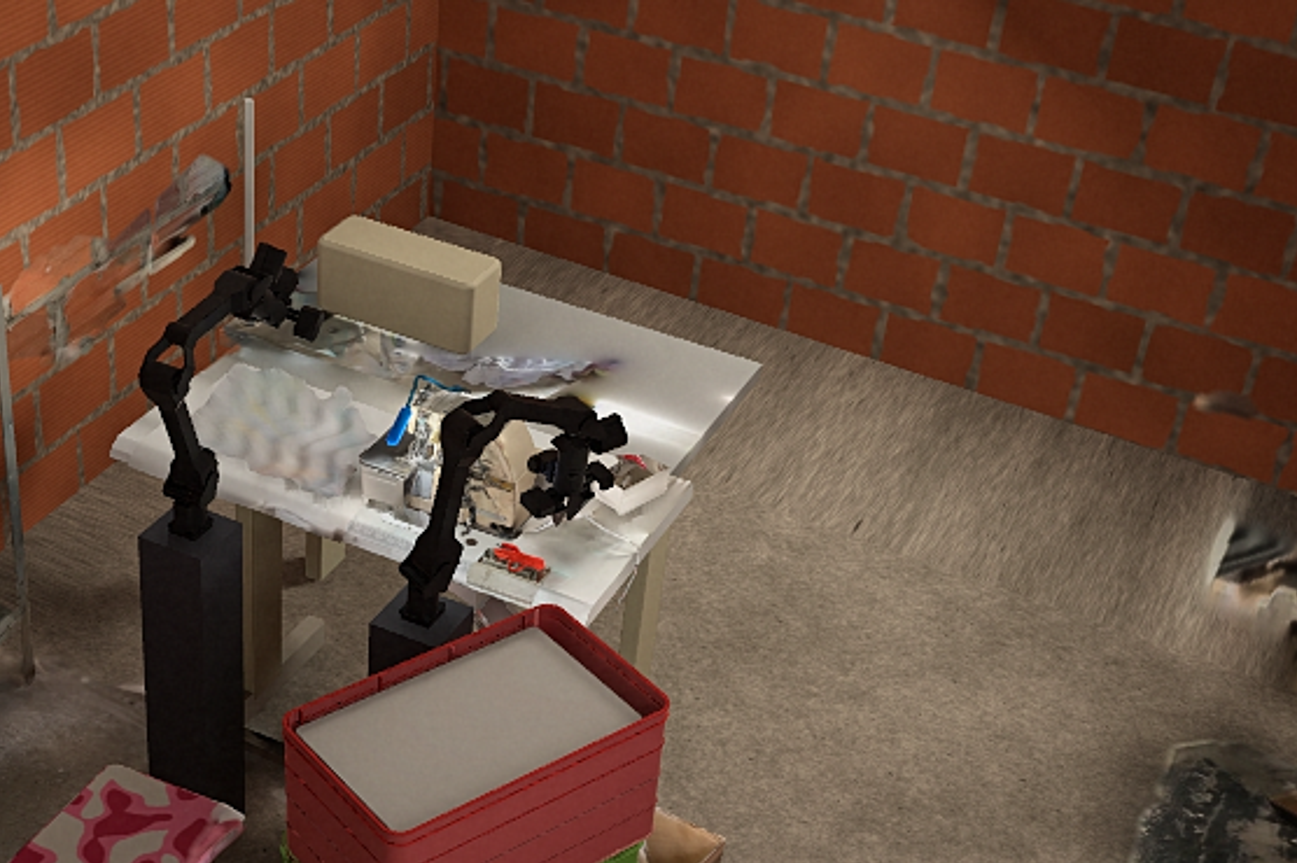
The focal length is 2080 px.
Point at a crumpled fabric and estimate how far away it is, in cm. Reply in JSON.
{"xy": [334, 437], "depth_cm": 417.7}
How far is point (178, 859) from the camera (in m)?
3.679
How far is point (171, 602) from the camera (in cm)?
395.2
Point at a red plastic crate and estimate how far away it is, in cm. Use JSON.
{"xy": [376, 803], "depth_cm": 331.9}
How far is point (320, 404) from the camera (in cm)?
430.4
